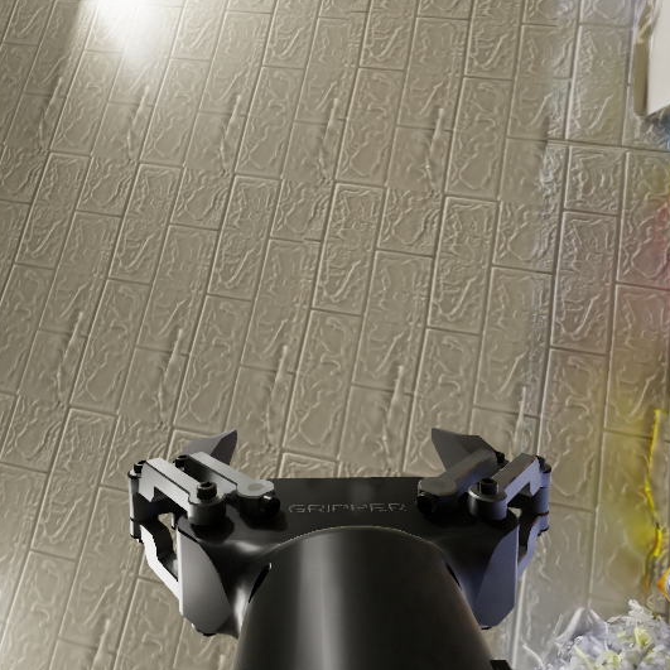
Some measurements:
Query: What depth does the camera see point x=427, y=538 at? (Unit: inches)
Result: 4.1 in
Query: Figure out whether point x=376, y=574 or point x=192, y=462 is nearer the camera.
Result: point x=376, y=574
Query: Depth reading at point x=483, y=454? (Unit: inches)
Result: 5.6 in
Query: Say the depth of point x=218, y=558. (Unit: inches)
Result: 4.0 in
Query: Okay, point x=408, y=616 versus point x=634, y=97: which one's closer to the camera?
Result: point x=408, y=616
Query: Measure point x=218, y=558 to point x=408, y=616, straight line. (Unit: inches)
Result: 2.1 in
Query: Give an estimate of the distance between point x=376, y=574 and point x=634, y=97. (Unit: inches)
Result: 32.7 in
